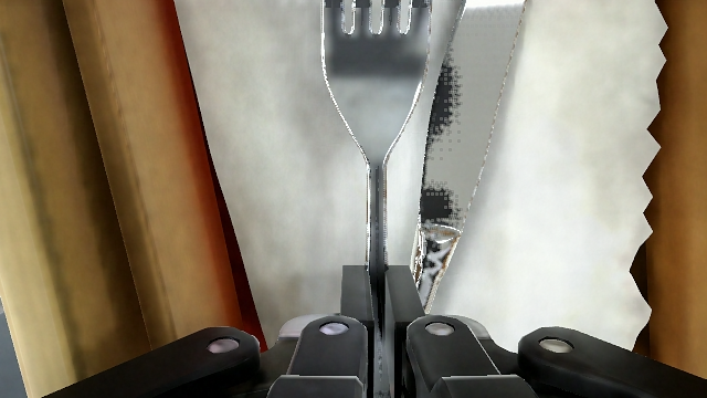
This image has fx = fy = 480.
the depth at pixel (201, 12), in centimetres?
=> It's about 13.6 centimetres away.
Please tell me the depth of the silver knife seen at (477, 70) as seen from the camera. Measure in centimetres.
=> 14.3 centimetres, roughly.
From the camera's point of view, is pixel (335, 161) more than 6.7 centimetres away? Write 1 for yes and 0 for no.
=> 1
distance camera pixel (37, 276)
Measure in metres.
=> Approximately 0.093 metres.
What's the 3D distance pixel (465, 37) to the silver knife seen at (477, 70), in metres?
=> They're about 0.010 metres apart.
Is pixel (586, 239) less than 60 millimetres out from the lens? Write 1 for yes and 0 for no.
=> 0
